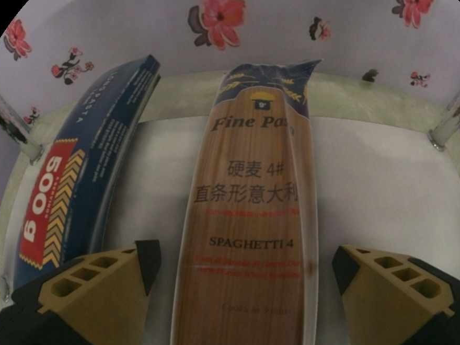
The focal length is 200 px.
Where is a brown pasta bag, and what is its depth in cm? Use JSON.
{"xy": [259, 343], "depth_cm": 6.1}
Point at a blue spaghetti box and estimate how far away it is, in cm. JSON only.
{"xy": [61, 200], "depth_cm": 7.6}
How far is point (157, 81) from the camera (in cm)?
15.5
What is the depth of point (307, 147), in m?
0.12
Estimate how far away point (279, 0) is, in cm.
18.6
